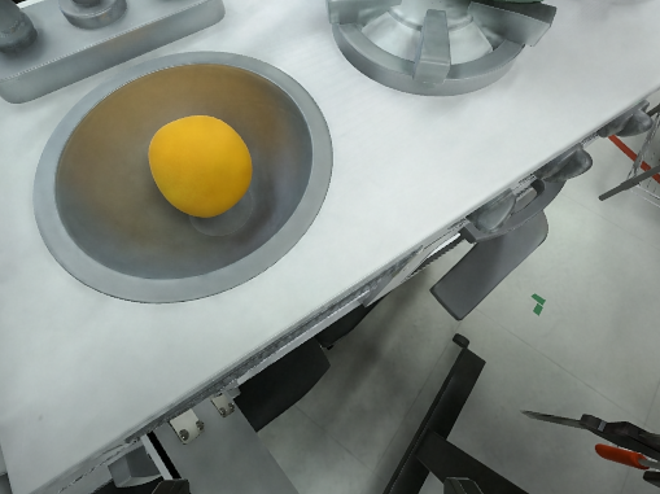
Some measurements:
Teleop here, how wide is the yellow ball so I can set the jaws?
6.1 cm
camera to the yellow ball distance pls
17.5 cm
